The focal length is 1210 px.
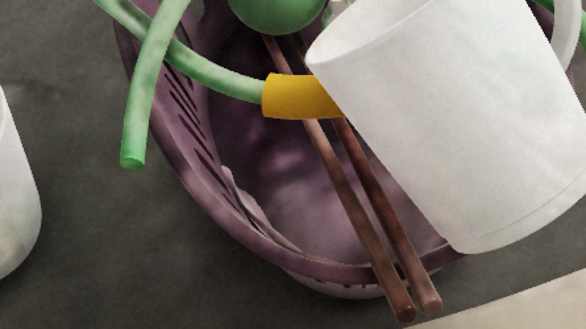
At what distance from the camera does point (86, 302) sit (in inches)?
20.15

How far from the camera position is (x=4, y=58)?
22.66 inches

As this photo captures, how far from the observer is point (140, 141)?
1.412 ft

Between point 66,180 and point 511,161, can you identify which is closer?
point 511,161

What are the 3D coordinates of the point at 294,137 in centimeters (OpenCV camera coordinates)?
(0.1, -1.2, 54.4)

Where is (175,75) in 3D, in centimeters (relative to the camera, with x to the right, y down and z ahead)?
(-4.9, -3.7, 50.7)

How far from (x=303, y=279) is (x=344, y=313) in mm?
24

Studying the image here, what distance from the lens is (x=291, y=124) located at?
54.8 centimetres

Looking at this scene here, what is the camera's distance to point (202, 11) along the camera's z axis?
1.921 ft

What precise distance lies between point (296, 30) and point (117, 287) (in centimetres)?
13.8

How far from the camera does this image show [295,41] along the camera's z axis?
54.3 cm

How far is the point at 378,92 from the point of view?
37.5cm

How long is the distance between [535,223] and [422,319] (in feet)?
0.420

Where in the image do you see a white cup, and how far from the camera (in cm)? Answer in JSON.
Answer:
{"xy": [493, 138], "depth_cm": 37.5}

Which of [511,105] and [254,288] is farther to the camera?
[254,288]

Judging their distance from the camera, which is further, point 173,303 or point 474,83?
point 173,303

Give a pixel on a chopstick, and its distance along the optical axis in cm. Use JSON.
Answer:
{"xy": [406, 315], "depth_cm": 38.9}

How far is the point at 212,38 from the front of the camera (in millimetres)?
561

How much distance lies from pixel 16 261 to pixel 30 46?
11.6 cm
